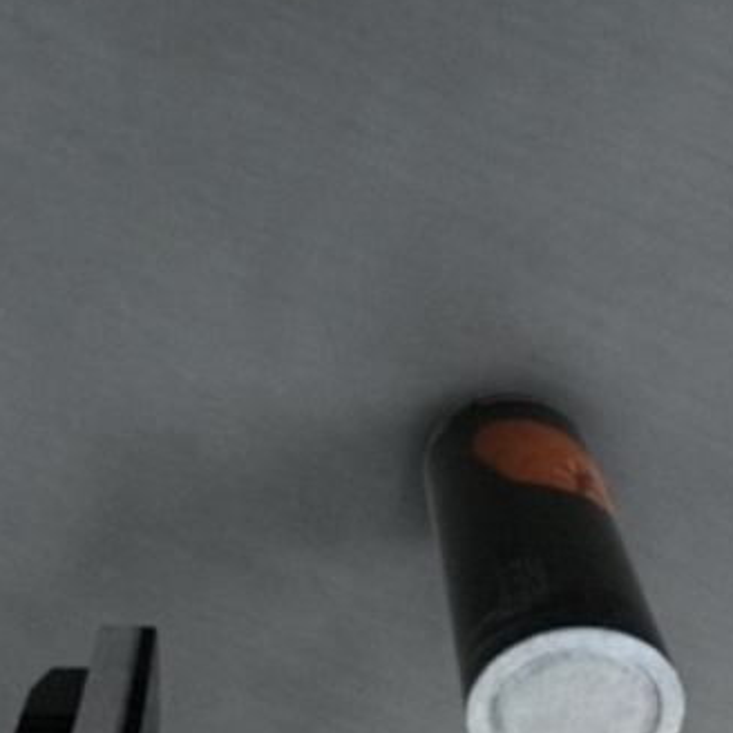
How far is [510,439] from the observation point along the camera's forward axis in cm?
30.1

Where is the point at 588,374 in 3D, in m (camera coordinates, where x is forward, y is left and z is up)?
(0.321, -0.053, -0.002)

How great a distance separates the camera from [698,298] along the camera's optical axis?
1.027 feet

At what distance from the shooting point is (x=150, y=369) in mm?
314

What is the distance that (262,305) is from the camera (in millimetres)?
307

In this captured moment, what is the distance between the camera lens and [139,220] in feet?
0.969

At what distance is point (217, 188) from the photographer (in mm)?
293

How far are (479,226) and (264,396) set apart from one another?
67 mm

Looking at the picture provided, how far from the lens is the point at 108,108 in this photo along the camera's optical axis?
282 mm

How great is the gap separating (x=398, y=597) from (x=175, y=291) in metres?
0.107

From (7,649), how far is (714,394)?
0.199 m

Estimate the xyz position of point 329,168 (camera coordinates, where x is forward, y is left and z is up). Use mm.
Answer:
(292, 9, 44)

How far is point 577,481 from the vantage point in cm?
28.9

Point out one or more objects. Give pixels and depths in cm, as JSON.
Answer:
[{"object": "small black container", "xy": [541, 532], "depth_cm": 26.9}]
